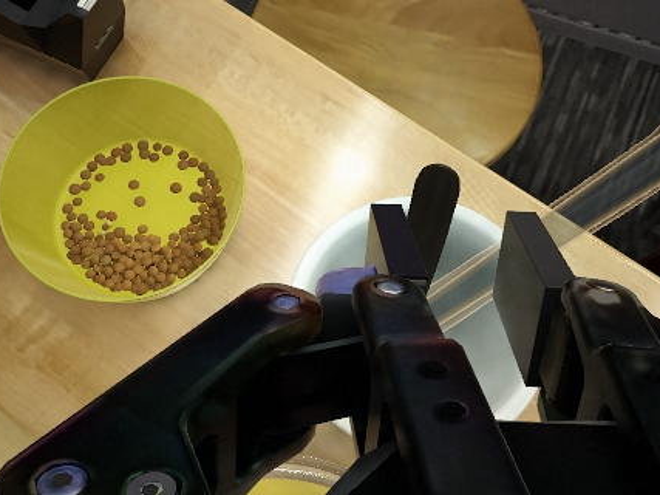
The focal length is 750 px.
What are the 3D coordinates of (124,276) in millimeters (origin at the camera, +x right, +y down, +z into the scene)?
(-108, 15, 395)

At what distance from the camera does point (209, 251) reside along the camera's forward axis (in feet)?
1.303

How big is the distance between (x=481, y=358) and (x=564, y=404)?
17.8cm

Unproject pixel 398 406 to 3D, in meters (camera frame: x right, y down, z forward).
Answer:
(0.008, 0.020, 0.093)

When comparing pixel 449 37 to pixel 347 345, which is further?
pixel 449 37

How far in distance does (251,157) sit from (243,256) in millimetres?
59

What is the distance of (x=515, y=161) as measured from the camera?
4.958 ft

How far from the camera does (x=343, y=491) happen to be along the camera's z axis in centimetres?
8.9

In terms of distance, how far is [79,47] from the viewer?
0.397m

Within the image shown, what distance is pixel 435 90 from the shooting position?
2.655 feet

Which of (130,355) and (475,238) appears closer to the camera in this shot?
(475,238)

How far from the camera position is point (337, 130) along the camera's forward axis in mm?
433

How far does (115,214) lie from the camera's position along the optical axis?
40.6cm

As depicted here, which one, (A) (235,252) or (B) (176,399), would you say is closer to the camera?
(B) (176,399)

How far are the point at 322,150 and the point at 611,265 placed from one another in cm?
17.1

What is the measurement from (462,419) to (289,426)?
0.138 ft

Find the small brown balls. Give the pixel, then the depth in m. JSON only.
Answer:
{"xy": [183, 157], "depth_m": 0.418}

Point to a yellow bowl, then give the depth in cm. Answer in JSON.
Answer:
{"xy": [108, 122], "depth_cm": 40.8}

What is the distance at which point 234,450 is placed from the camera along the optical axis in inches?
4.28
